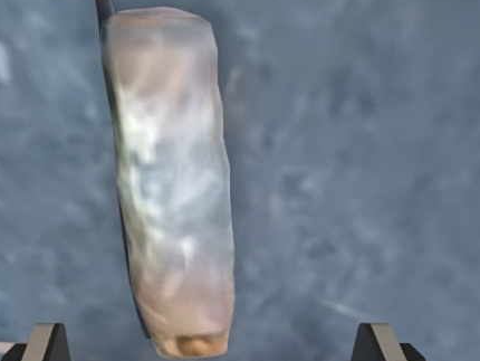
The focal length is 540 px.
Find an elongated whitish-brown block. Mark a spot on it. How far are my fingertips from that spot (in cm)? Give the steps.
Where the fingertips would meet: pixel (210, 337), depth ≈ 15.2 cm
Elongated whitish-brown block: pixel (149, 78), depth ≈ 19.1 cm
Ahead = object depth - fingertip depth = 19.1 - 15.2 = 3.9 cm
Right of the fingertips ≈ -2.0 cm
Down from the fingertips ≈ -8.5 cm
Total distance = sqrt(ahead^2 + right^2 + down^2) = sqrt(3.9^2 + (-2.0)^2 + (-8.5)^2) = 9.6 cm
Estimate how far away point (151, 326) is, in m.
0.248
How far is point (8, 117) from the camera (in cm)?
21.4
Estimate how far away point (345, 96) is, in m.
0.205
